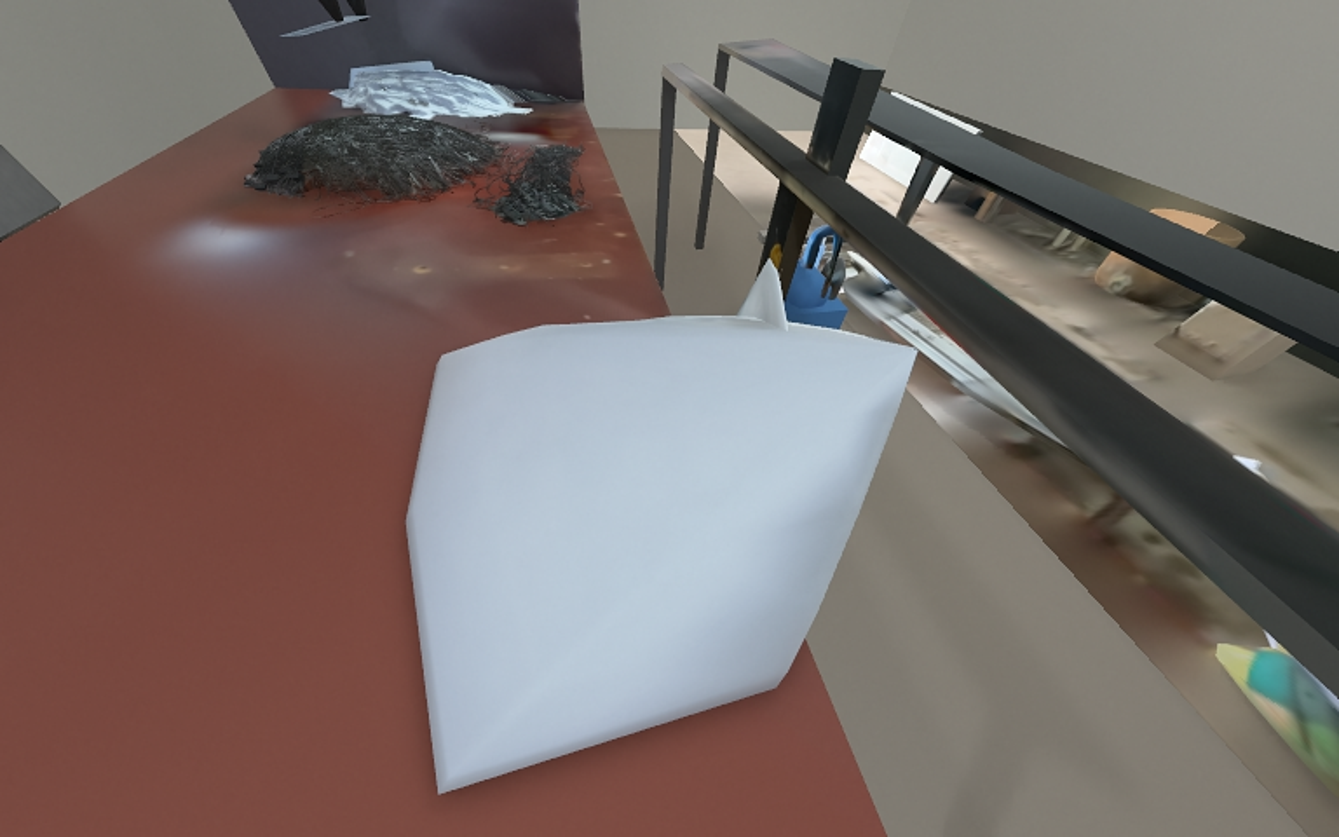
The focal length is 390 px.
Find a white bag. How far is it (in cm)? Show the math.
Pixel: (539, 511)
Edges: (413, 581), (883, 446)
Span in the image = √((883 - 413)² + (581 - 446)²) = 489 px
True span ≈ 23.2 cm
Depth = focal length × true span / span in the image = 390 × 23.2 / 489 = 18.5 cm
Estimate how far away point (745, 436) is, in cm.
18.9
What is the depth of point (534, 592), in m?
0.163
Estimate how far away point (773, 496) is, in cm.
17.3
